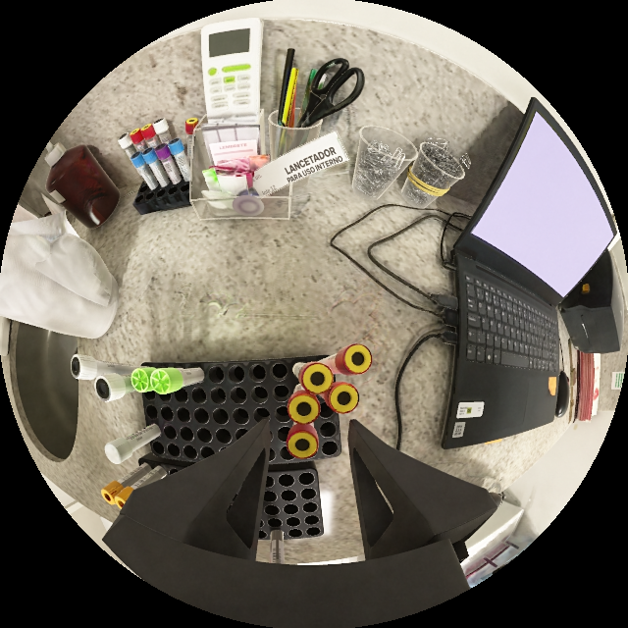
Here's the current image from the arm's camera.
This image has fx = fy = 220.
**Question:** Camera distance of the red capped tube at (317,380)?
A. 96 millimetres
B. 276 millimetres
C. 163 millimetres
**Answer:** A

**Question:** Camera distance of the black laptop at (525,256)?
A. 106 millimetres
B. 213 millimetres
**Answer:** B

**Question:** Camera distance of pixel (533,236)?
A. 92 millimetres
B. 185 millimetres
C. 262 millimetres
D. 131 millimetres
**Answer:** B

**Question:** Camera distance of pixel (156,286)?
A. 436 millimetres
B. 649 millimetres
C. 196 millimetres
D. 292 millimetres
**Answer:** C

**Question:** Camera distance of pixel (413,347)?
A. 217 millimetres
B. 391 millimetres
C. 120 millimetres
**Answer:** A

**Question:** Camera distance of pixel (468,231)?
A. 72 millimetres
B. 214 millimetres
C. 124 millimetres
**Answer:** B

